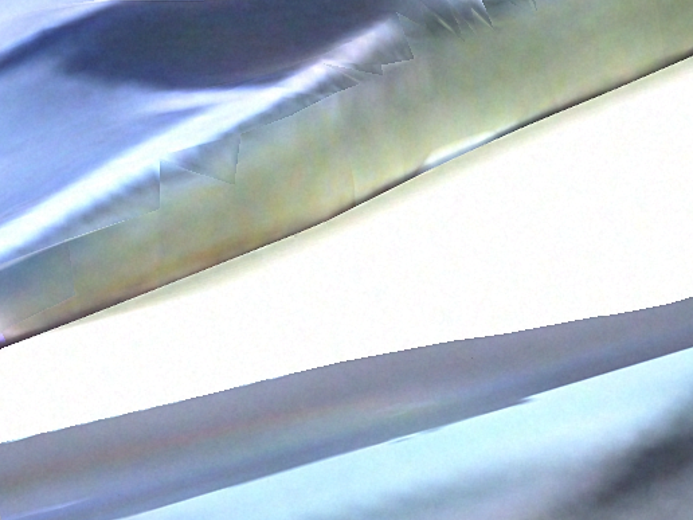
> What's the distance from my viewpoint to the point at [343, 141]? Answer in a sentence.
The point at [343, 141] appears at a camera distance of 74.6 centimetres.
> Determine the distance from the point at [73, 235] to the point at [497, 499]. Answer in a sentence.
The 3D distance between the point at [73, 235] and the point at [497, 499] comes to 25.1 centimetres.
> How far is the point at [497, 499] from where the picture was taken? Answer in a sentence.
In this image, the depth of the point at [497, 499] is roughly 45.6 centimetres.
